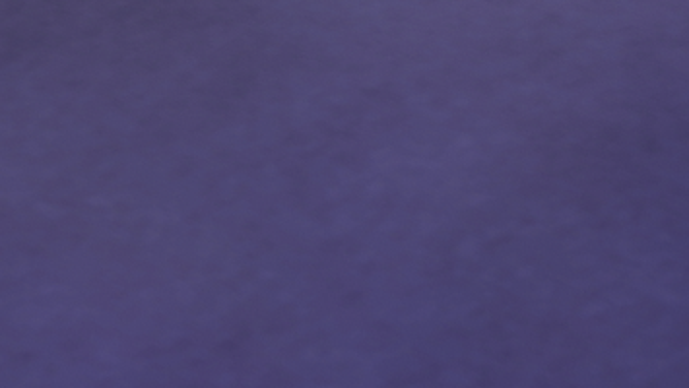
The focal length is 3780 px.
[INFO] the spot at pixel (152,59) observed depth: 41.1 inches
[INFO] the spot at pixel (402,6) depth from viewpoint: 41.5 inches
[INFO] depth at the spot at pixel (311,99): 40.2 inches
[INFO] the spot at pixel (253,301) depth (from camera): 37.4 inches
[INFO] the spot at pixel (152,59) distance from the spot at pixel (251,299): 4.6 inches
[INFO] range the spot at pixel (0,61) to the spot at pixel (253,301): 5.5 inches
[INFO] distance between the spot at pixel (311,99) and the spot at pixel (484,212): 2.9 inches
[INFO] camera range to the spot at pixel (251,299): 37.5 inches
